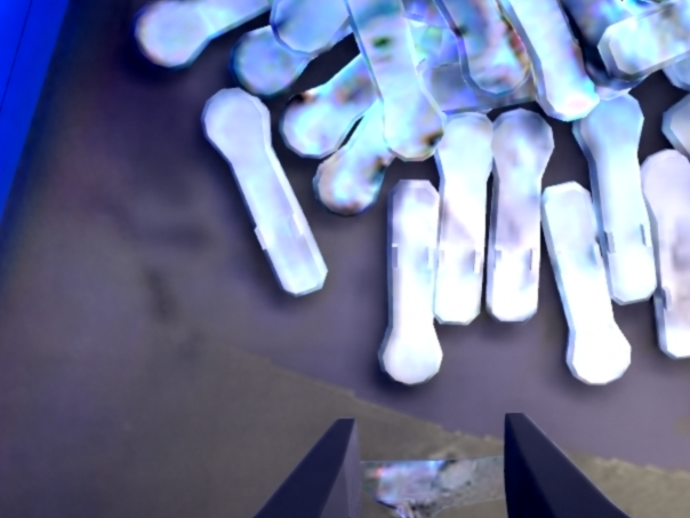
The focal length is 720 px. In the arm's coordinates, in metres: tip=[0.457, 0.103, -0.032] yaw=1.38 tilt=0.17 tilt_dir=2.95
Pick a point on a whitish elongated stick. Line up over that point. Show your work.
Whitish elongated stick: pixel (414, 300)
Going straight down, the gripper lands at: (428, 371)
Error right in the picture ~ -0.002 m
Error up in the picture ~ 0.015 m
Picture right, in the arm's axes = (cos(yaw), sin(yaw)) = (cos(1.38), sin(1.38)) = (0.190, 0.982)
Picture up, in the arm's axes = (-sin(yaw), cos(yaw)) = (-0.982, 0.190)
Move = error right * picture right + error up * picture up = -0.002 * (0.190, 0.982) + 0.015 * (-0.982, 0.190) = (-0.015, 0.001) m
New position = tip + move = (0.457, 0.103) + (-0.015, 0.001) = (0.442, 0.104) m
Length of the move = sqrt((-0.015)**2 + 0.001**2) = 0.015 m
Lined up to begin with (within 0.02 m)? 0.015 < 0.02, so yes
